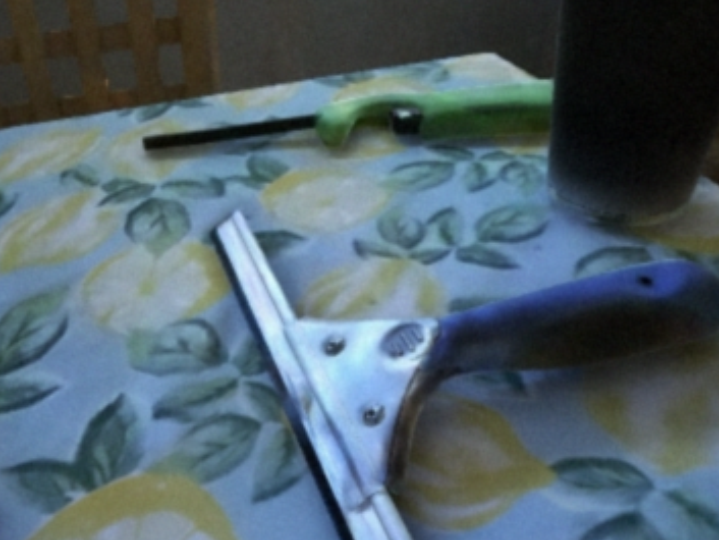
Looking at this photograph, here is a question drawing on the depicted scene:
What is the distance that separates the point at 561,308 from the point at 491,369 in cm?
3.5

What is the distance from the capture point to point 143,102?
71.4 cm

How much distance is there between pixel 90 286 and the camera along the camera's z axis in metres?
0.346

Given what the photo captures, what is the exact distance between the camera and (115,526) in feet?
0.771

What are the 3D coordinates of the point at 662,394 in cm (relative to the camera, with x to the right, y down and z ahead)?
(11.2, 4.7, 29.1)

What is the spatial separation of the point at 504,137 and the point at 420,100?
61mm

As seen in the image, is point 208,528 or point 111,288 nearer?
point 208,528

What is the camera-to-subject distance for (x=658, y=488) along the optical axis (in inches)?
10.02

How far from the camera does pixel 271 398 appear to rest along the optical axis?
0.935 ft

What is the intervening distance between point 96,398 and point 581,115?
258mm

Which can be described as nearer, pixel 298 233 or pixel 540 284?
pixel 540 284

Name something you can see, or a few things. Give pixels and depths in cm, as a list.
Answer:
- green lighter [493, 102]: 48.4 cm
- black tumbler [630, 84]: 34.2 cm
- squeegee [349, 375]: 26.9 cm

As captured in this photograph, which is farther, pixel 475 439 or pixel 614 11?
pixel 614 11

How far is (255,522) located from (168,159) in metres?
0.285

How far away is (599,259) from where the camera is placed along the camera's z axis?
365mm

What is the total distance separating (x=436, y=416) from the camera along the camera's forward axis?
0.915 ft

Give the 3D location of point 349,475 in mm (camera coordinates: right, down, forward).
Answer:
(-4, 68, 243)

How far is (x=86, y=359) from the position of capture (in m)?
0.302
